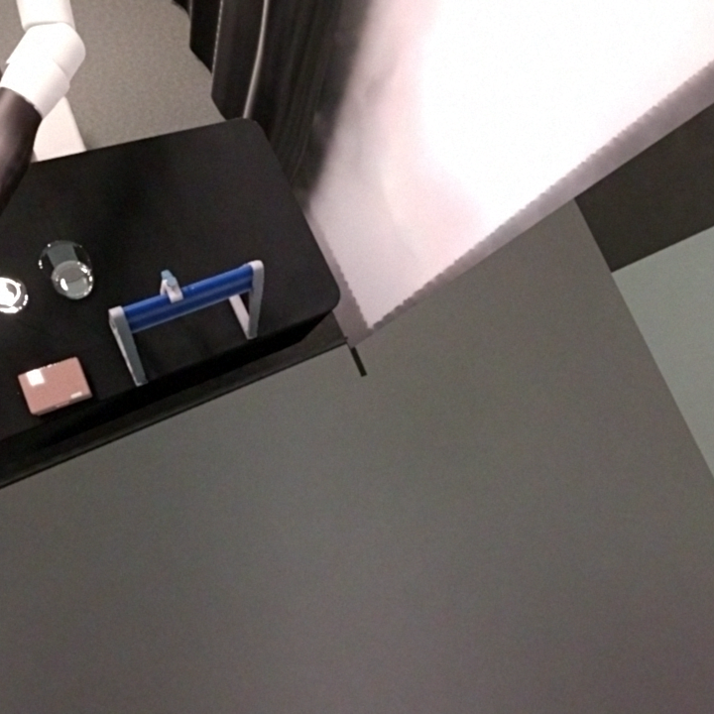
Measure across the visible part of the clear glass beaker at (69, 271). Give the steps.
Physical size: about 13.4 cm
Endpoints: (54, 242), (82, 297)
Size in pixels = sqrt((82 - 54)^2 + (297 - 242)^2) = 62 px
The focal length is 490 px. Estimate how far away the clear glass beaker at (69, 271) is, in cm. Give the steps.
Distance from the camera = focal length * physical size / size in pixels = 490 * 13.4 / 62 = 105.9 cm
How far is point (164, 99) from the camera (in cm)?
211.9
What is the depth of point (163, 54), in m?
2.168
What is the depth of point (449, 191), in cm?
125.4
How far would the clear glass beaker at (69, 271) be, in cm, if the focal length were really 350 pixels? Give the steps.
Distance from the camera = focal length * physical size / size in pixels = 350 * 13.4 / 62 = 75.6 cm
